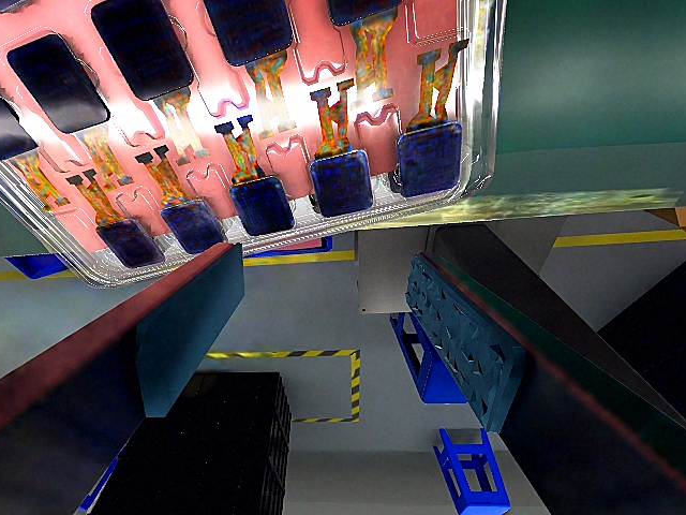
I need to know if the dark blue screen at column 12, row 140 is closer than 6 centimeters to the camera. No.
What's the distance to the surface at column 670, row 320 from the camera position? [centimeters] Depth: 132.4 centimeters.
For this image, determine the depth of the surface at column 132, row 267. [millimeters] Depth: 188 millimeters.
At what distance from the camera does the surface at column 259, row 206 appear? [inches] It's about 6.6 inches away.
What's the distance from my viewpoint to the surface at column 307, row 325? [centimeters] It's about 144.0 centimeters away.
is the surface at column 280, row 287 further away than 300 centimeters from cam No.
